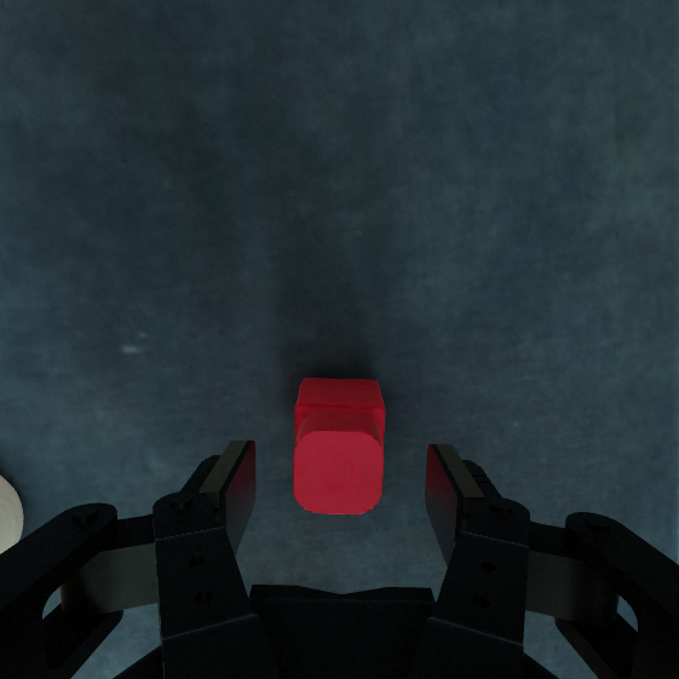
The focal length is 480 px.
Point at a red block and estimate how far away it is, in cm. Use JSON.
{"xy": [321, 448], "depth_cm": 15.0}
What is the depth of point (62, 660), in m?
0.088
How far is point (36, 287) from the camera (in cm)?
19.8
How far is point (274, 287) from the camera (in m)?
0.198
